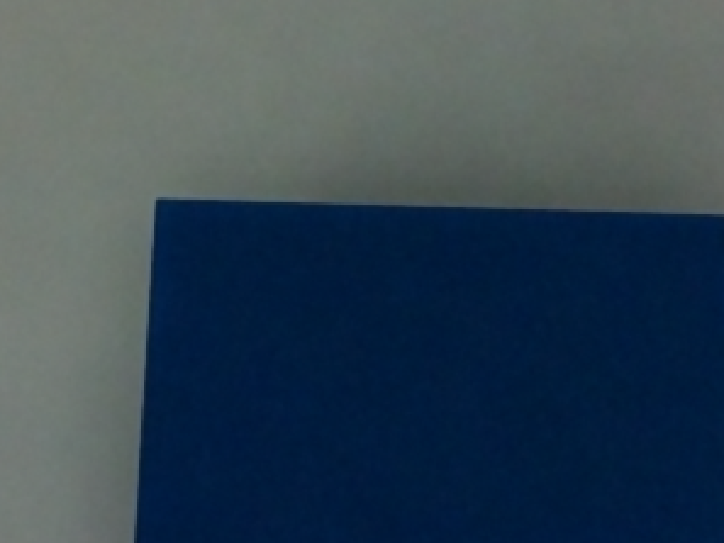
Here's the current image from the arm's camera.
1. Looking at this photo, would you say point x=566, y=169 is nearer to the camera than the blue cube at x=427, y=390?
no
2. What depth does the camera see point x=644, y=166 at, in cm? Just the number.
20.1
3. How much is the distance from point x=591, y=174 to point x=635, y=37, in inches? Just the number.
0.7
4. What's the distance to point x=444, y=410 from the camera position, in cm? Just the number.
14.5
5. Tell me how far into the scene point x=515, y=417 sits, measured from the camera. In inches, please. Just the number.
5.7
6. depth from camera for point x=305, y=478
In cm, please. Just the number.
14.4
